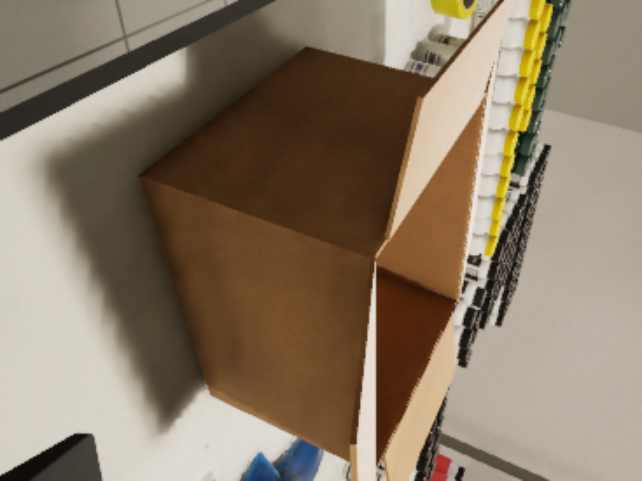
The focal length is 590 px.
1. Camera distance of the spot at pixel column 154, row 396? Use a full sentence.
Looking through the camera, the spot at pixel column 154, row 396 is about 0.454 meters away.
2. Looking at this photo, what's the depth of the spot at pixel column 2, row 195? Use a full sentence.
The z-distance from the camera to the spot at pixel column 2, row 195 is 0.290 meters.
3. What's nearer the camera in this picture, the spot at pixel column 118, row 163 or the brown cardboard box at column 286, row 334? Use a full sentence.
Comparing the spot at pixel column 118, row 163 and the brown cardboard box at column 286, row 334, the smaller distance from the camera belongs to the spot at pixel column 118, row 163.
